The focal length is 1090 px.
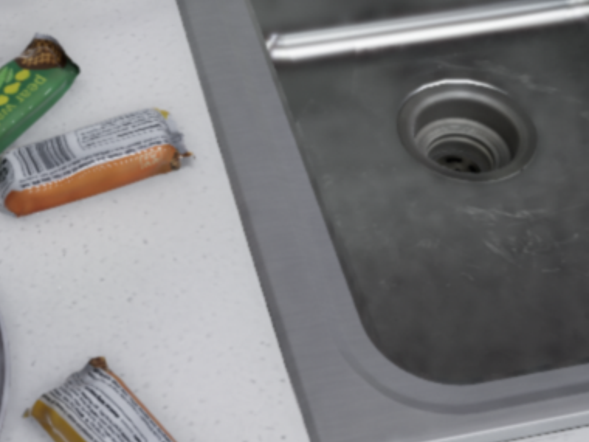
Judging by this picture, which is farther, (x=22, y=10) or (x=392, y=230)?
(x=392, y=230)

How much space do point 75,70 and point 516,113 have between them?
387mm

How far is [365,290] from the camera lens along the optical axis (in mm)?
777

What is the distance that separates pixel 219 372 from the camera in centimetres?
58.4

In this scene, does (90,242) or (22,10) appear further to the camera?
(22,10)

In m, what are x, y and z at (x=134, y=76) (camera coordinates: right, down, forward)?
(-0.108, -0.097, 0.725)

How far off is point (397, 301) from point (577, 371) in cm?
19.0

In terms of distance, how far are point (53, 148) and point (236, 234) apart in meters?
0.12

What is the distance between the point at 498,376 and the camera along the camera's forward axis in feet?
1.96

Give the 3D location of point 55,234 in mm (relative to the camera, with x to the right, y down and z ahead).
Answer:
(-142, 9, 636)

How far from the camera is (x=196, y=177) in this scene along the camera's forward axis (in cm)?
67.0

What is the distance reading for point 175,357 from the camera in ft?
1.93

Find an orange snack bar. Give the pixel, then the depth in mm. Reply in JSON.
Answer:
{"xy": [17, 185], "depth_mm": 629}

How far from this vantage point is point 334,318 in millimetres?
611

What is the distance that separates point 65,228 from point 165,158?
7.3cm

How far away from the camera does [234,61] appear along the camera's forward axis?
732 millimetres

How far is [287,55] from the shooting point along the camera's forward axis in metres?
0.92

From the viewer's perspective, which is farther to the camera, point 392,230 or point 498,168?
point 498,168
